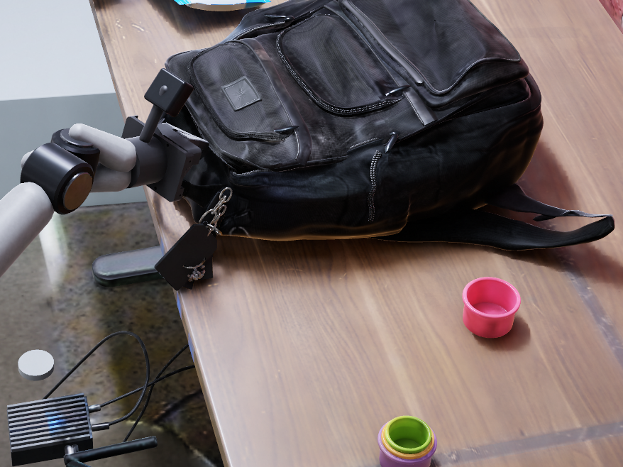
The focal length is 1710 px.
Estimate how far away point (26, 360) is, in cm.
268.6
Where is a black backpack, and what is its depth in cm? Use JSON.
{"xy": [346, 75], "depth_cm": 213.0}
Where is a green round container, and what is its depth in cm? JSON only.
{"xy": [418, 435], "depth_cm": 184.3}
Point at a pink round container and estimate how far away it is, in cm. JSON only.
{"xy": [482, 316], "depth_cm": 196.6}
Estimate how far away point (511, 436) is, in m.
1.880
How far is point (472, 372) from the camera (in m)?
1.950
